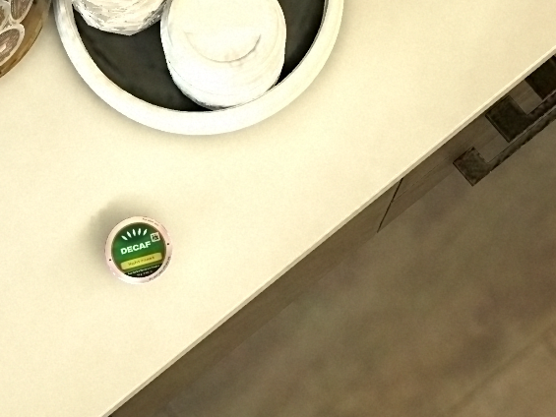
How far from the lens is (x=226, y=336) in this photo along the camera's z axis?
1596mm

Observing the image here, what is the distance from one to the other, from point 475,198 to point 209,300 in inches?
37.06

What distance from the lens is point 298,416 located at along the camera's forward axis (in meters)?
1.955

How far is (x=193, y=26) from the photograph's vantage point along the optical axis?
3.434 feet

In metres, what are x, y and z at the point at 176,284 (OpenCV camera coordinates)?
(-0.078, 0.059, 1.113)

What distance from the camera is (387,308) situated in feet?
6.473

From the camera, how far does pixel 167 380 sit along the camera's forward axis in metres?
1.533

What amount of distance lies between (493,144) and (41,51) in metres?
0.989

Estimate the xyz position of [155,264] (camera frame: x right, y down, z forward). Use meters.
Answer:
(-0.091, 0.042, 1.070)

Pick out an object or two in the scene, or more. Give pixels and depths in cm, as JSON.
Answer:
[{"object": "cup lid", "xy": [213, 34], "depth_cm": 104.9}]

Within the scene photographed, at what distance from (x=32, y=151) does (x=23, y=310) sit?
125mm

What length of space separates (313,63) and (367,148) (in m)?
0.080

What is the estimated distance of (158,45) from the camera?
1126 millimetres

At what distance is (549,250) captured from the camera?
198.1 cm

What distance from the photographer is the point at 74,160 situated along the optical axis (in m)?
1.127
